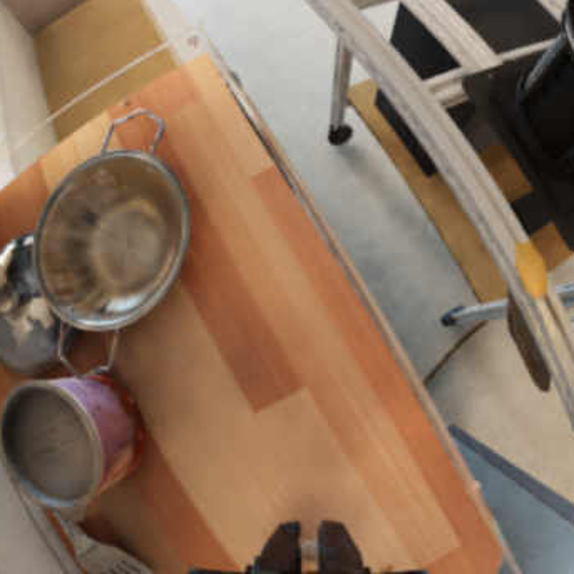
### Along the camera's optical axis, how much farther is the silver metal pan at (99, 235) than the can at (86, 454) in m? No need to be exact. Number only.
0.06

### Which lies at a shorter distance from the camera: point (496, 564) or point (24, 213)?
point (496, 564)

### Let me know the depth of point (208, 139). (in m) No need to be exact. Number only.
0.22

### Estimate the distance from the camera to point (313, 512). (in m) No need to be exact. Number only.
0.19

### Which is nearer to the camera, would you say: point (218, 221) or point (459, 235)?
point (218, 221)

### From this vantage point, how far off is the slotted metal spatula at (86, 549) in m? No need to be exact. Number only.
0.18

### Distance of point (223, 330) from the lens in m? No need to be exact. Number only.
0.21

